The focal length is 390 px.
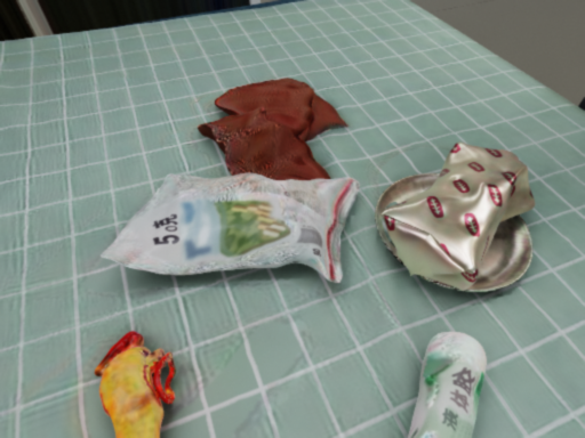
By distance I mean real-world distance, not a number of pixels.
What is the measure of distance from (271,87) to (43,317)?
1.131 ft

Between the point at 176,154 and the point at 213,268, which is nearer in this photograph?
the point at 213,268

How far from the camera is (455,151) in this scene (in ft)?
1.249

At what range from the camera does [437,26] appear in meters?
0.656

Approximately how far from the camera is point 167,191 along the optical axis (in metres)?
0.357

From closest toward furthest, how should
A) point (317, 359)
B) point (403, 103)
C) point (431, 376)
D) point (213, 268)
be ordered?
1. point (431, 376)
2. point (317, 359)
3. point (213, 268)
4. point (403, 103)

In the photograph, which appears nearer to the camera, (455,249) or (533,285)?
(455,249)

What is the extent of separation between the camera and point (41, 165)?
416 millimetres

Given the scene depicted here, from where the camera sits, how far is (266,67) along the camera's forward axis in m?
0.559

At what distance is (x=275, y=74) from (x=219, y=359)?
0.402 m

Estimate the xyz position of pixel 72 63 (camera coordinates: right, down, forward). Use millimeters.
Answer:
(-312, -221, 557)

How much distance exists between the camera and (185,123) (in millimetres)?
471

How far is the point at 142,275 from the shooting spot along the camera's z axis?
1.090 ft

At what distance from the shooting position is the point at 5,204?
379 millimetres

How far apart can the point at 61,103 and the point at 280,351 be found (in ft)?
1.386

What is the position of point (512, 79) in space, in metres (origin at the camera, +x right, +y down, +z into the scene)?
(0.309, -0.197, 0.551)

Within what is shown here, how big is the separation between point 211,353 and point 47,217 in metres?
0.215
